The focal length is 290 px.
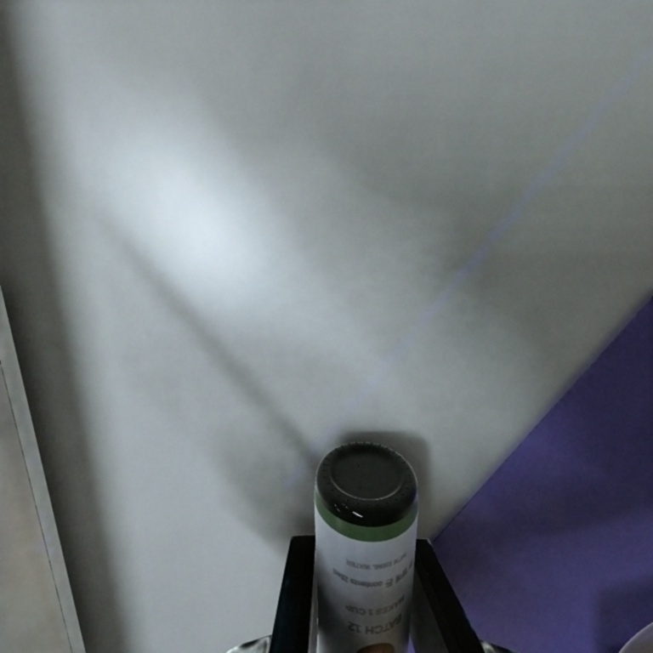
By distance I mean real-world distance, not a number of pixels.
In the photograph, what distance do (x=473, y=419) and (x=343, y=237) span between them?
0.064 metres

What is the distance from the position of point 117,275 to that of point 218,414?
0.145 feet

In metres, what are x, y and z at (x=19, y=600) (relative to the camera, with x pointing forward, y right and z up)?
(0.074, -0.078, -0.070)

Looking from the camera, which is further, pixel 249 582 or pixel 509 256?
pixel 249 582

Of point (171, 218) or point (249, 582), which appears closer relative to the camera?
point (171, 218)

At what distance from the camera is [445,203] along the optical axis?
0.069m

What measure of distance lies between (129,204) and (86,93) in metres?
0.023

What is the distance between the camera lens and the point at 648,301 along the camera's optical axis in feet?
0.247

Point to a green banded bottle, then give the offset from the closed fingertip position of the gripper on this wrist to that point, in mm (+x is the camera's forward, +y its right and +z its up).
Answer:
(359, 482), offset (-17, -2, 34)

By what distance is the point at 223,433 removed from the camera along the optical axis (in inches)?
3.27

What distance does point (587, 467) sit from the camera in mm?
87

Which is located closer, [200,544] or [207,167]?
[207,167]

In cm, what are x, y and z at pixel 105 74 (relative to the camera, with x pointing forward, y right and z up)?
(6.2, -4.7, 5.4)

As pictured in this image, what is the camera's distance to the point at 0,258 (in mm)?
70

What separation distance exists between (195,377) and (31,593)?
7.1 cm

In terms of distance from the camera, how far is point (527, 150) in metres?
0.067

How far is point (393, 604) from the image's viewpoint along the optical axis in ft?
0.203

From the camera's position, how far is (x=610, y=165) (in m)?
0.068
